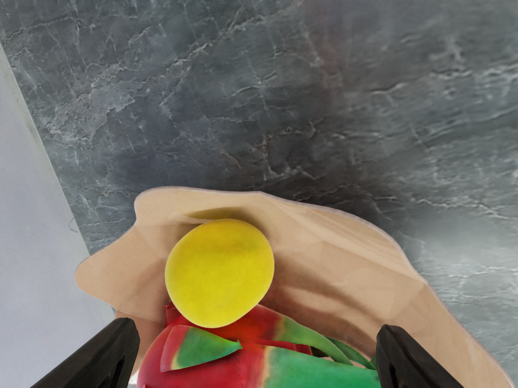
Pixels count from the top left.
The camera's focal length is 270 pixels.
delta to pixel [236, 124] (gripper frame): 0.016 m to the left, 0.051 m up, 0.116 m forward
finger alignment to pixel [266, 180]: 0.005 m to the right, 0.014 m up
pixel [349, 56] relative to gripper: 0.047 m to the right, 0.090 m up, 0.099 m forward
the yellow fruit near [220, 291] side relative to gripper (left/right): Left
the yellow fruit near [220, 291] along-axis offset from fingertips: 0.034 m
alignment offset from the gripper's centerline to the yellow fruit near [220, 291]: 0.018 m to the left, 0.013 m down
